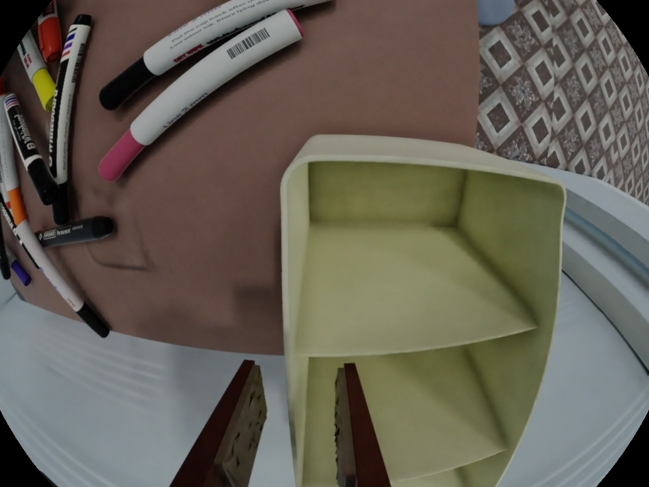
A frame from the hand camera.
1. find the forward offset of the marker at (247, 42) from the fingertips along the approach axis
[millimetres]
Roughly 23 millimetres
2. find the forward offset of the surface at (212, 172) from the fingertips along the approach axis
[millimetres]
Roughly 59 millimetres
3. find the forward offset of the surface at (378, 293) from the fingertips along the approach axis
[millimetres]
Roughly 16 millimetres
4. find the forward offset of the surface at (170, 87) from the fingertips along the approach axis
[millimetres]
Roughly 28 millimetres
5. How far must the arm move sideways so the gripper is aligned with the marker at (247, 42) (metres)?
Left: 0.023 metres
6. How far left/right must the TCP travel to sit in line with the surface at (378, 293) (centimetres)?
Right: 2.7 centimetres
